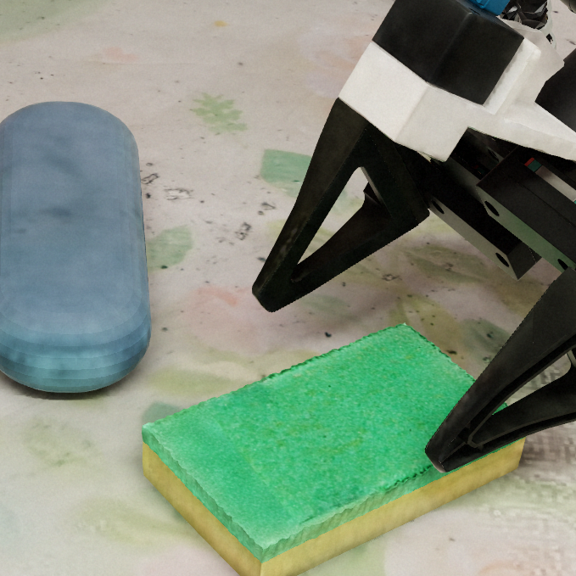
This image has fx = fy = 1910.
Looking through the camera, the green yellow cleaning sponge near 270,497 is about 24.2 inches away.
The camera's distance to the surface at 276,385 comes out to 26.0 inches.
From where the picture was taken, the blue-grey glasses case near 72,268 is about 26.8 inches away.
